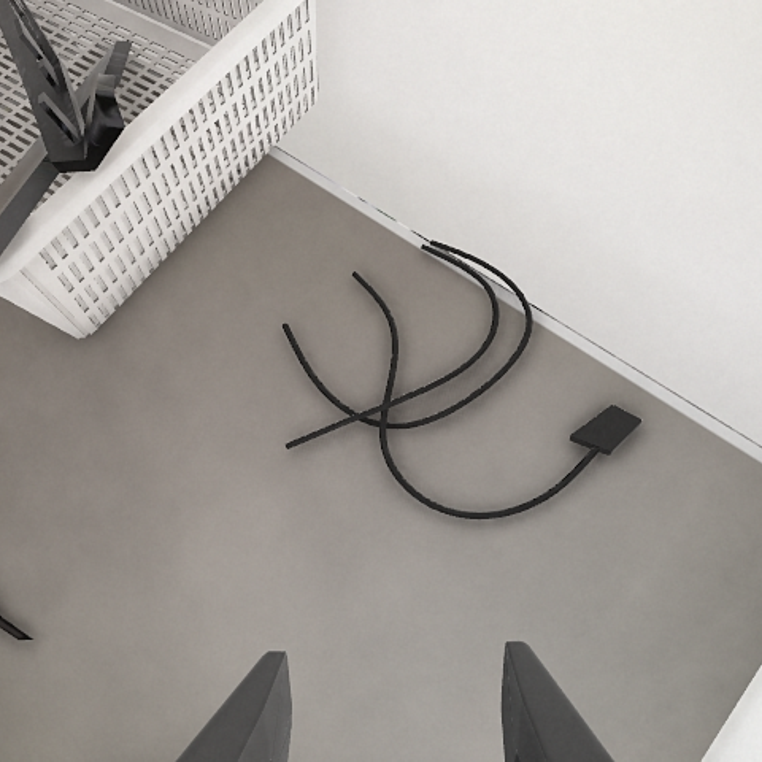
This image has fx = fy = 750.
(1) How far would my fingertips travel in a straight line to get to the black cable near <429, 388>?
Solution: The black cable near <429, 388> is located 29.7 centimetres from the end effector's fingertips.
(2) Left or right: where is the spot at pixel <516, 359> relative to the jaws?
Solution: To line up with the spot at pixel <516, 359>, the gripper must shift right.
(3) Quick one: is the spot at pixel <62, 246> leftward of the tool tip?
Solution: Yes.
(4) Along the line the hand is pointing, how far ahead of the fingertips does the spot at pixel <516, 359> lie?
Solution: The forward distance from the fingertips along the approach axis to the spot at pixel <516, 359> is 29.5 centimetres.
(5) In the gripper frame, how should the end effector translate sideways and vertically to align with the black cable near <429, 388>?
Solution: In gripper coordinates, pointing the fingers straight at the black cable near <429, 388> calls for a shift of 1.1 centimetres right and 9.0 centimetres down.
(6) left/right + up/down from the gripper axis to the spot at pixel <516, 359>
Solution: The alignment correction needed for the spot at pixel <516, 359> in gripper coordinates is 6.0 centimetres right and 7.9 centimetres down.
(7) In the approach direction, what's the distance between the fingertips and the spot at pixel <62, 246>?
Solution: The axial distance from the jaws to the spot at pixel <62, 246> is 29.1 centimetres.
